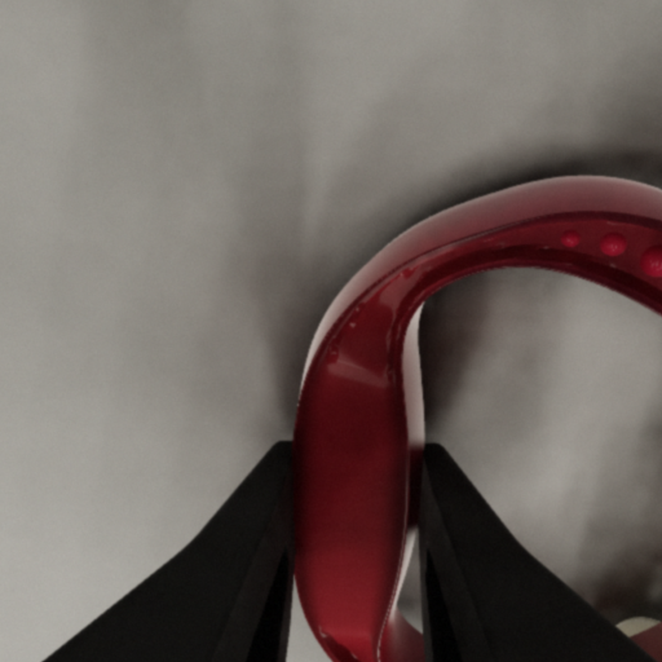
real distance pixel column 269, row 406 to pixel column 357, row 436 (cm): 2.3
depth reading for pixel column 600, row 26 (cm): 8.7
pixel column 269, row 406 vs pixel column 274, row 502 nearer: pixel column 274, row 502
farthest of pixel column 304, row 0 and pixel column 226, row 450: pixel column 226, row 450
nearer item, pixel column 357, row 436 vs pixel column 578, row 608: pixel column 578, row 608
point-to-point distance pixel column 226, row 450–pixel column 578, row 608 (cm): 7.1
